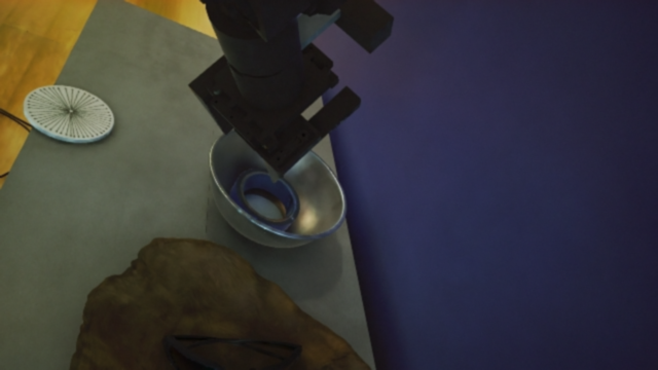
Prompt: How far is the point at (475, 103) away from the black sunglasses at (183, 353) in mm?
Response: 434 millimeters

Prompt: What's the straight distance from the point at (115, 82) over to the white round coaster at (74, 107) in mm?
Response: 101 millimeters

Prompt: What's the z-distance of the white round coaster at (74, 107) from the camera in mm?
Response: 628 millimeters

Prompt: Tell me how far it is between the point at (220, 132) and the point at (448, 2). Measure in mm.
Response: 395 millimeters

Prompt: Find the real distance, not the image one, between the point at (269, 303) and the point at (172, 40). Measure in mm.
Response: 561 millimeters

